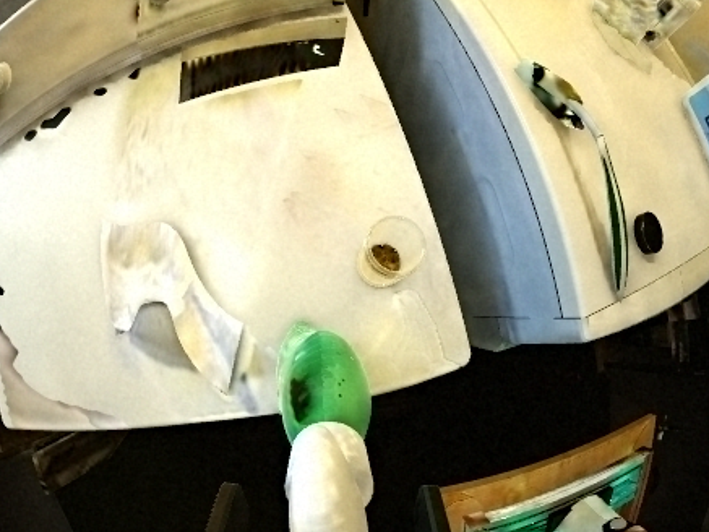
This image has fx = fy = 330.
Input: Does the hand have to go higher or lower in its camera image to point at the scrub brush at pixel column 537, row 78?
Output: Up
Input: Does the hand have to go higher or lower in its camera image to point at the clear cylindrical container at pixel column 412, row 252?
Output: Up
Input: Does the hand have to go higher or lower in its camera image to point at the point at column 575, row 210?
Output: Up
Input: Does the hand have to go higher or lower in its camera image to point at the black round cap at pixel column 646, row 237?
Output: Up
